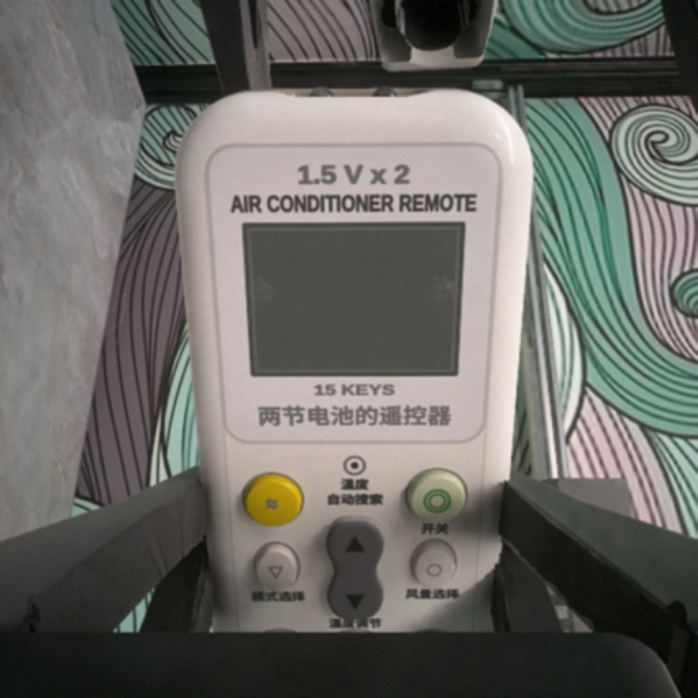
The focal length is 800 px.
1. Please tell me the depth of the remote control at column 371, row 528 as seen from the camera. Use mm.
124 millimeters
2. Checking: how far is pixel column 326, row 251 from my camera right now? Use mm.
109 millimeters
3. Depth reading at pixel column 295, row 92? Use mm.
110 millimeters
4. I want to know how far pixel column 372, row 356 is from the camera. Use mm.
115 millimeters
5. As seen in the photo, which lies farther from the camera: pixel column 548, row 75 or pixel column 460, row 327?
pixel column 548, row 75
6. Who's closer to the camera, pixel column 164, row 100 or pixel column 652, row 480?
pixel column 652, row 480
